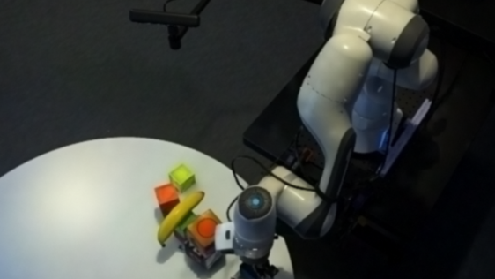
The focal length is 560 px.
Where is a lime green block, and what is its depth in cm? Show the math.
Pixel: (187, 180)
Edges: (175, 167), (189, 187)
Apparent size = sqrt((189 - 175)^2 + (187 - 167)^2) = 24 px
True size ≈ 7.2 cm
Distance = focal length * true size / apparent size = 560 * 7.2 / 24 = 168.0 cm
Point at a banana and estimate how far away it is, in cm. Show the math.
Pixel: (171, 227)
Edges: (158, 240), (197, 191)
Apparent size = sqrt((197 - 158)^2 + (240 - 191)^2) = 63 px
True size ≈ 16.5 cm
Distance = focal length * true size / apparent size = 560 * 16.5 / 63 = 146.7 cm
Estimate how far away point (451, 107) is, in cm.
180.3
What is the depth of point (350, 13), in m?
1.042
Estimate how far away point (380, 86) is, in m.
1.460
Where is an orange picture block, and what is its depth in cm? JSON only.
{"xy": [202, 224], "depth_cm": 140.1}
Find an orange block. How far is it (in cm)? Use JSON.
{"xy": [165, 194], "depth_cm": 150.3}
